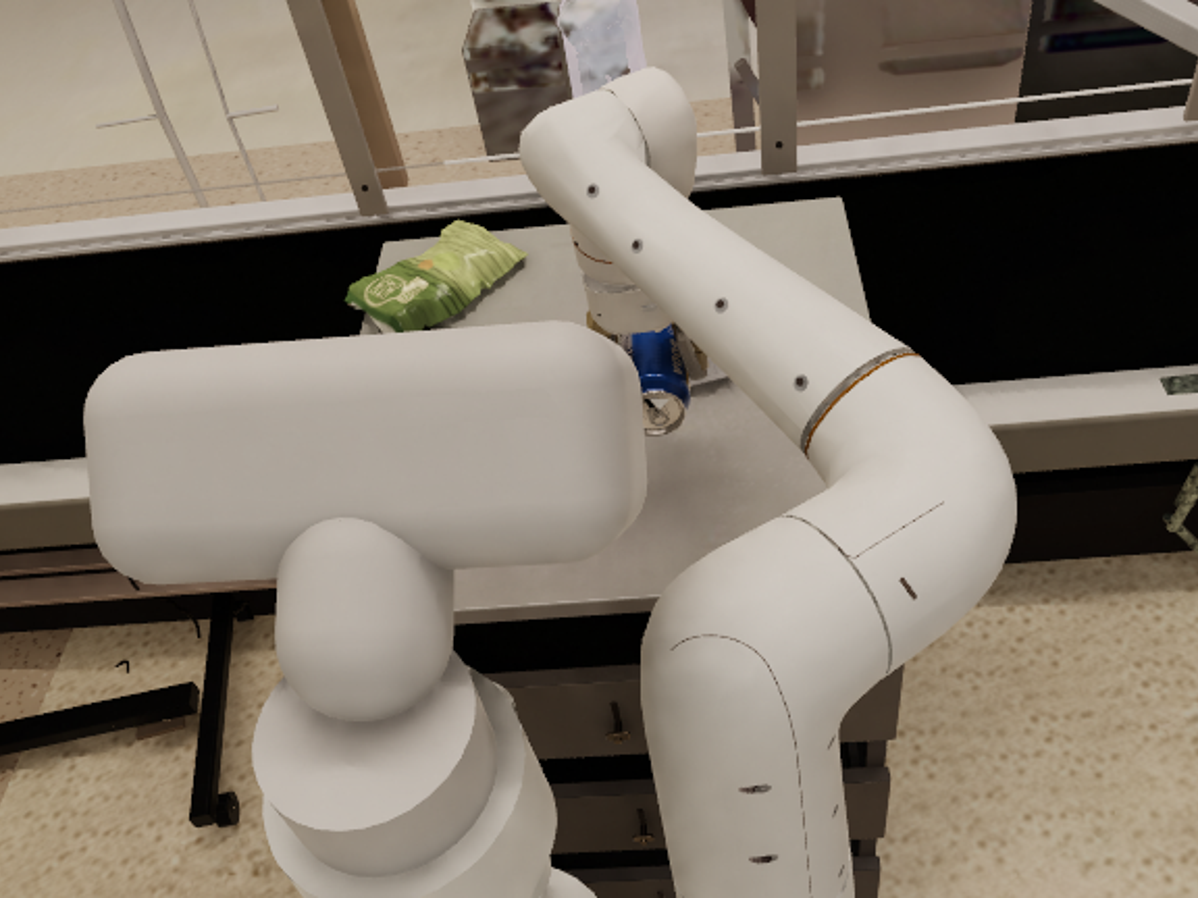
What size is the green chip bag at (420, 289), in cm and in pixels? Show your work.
Actual size ≈ 18.4 cm
Opposite edges: (372, 319), (499, 241)
Apparent size = √((499 - 372)² + (319 - 241)²) = 149 px
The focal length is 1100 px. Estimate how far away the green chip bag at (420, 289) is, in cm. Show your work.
Depth = focal length × actual size / apparent size = 1100 × 18.4 / 149 = 135.8 cm
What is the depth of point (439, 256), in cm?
133.0
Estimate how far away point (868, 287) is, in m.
1.606
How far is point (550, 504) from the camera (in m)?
0.427
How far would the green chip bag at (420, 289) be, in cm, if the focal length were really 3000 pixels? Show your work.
Depth = focal length × actual size / apparent size = 3000 × 18.4 / 149 = 370.5 cm
